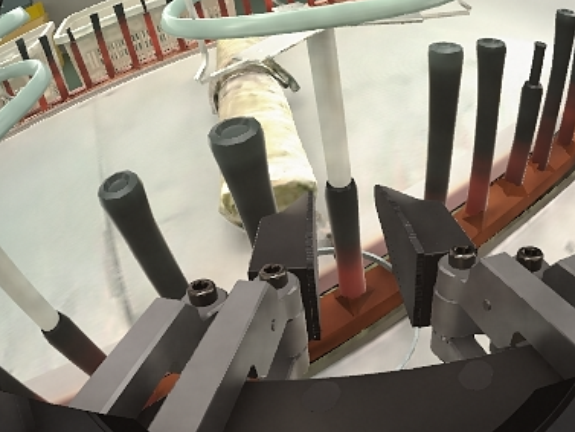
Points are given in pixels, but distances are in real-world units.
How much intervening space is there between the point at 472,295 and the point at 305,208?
0.056 metres

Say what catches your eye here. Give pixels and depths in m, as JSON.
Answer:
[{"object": "coil", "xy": [392, 8], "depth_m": 0.079}, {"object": "red peg rack", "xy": [491, 52], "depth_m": 0.179}]

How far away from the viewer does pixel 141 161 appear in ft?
1.476

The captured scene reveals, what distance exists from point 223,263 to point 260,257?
0.763 feet

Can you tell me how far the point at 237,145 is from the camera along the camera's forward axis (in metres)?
0.132

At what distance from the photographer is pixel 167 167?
0.428 meters

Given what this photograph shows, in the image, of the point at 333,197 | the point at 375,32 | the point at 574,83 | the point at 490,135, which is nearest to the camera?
the point at 333,197

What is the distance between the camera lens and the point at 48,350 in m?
0.268

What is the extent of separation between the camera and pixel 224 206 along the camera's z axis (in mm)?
294

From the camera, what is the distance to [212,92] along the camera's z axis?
1.502ft

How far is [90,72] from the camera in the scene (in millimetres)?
850

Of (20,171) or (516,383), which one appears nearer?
(516,383)

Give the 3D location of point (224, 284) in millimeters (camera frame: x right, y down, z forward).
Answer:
(-48, 53, 293)

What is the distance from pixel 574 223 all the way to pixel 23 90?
0.372 metres

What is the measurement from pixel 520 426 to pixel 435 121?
0.197 metres

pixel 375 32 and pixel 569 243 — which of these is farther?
pixel 375 32

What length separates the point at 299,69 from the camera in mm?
563

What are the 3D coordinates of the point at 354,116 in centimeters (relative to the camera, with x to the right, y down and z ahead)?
(7.7, -11.4, 43.4)
